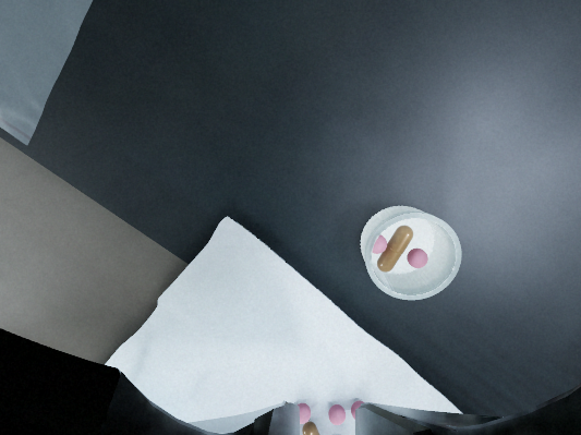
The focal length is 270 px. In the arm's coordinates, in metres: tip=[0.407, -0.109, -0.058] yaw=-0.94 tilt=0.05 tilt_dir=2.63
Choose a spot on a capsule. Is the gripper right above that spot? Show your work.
Capsule: pixel (386, 261)
Going straight down, the gripper lands at: (326, 321)
Offset right in the picture: about 0.023 m
Offset up in the picture: about 0.030 m
Picture right, in the arm's axes = (cos(yaw), sin(yaw)) = (cos(-0.94), sin(-0.94)) = (0.590, -0.808)
Picture up, in the arm's axes = (-sin(yaw), cos(yaw)) = (0.808, 0.590)
Move = offset right * picture right + offset up * picture up = 0.023 * (0.590, -0.808) + 0.030 * (0.808, 0.590) = (0.038, -0.001) m
New position = tip + move = (0.407, -0.109) + (0.038, -0.001) = (0.445, -0.110) m
Length of the move = sqrt(0.038^2 + (-0.001)^2) = 0.038 m
Lined up (within 0.02 m)? 0.038 >= 0.02, so no
